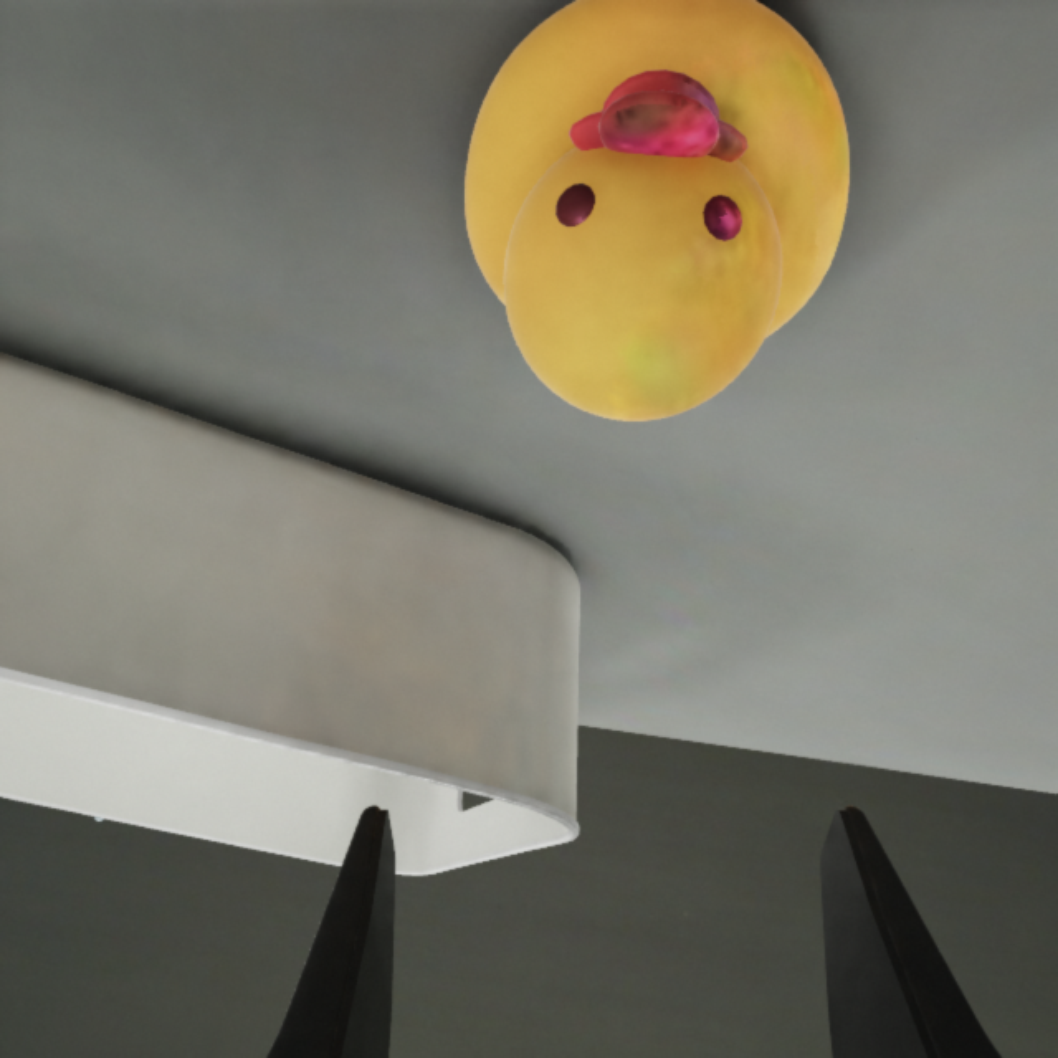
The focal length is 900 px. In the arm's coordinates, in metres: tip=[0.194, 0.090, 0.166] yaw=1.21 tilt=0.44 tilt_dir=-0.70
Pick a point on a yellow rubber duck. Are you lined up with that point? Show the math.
Yellow rubber duck: pixel (655, 227)
Spot straight below the gripper: (662, 337)
Gap right in the picture ≈ -0.005 m
Gap up in the picture ≈ 0.041 m
Picture right, in the arm's axes = (cos(yaw), sin(yaw)) = (cos(1.21), sin(1.21)) = (0.353, 0.936)
Picture up, in the arm's axes = (-sin(yaw), cos(yaw)) = (-0.936, 0.353)
Move = gap right × picture right + gap up × picture up = -0.005 × (0.353, 0.936) + 0.041 × (-0.936, 0.353) = (-0.040, 0.010) m
Target = tip + move = (0.194, 0.090) + (-0.040, 0.010) = (0.154, 0.100) m
Distance to move = √((-0.040)² + 0.010²) = 0.041 m
Lined up (within 0.02 m)? 0.041 ≥ 0.02, so no
